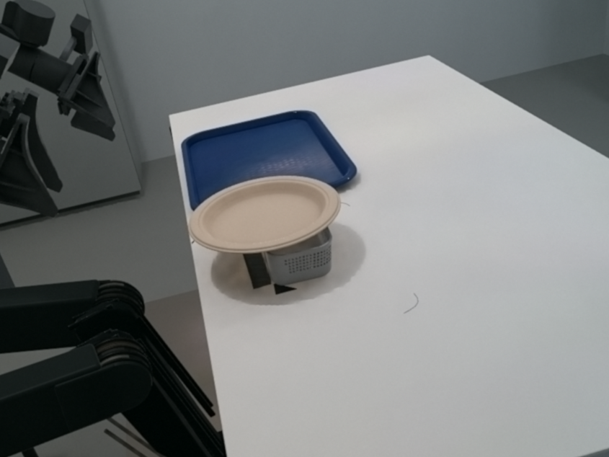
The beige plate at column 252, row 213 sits 1.0 m from the camera.
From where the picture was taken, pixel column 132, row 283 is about 2.4 m away.
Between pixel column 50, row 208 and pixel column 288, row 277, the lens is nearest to pixel column 50, row 208.
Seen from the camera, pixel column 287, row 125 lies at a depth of 1.5 m.
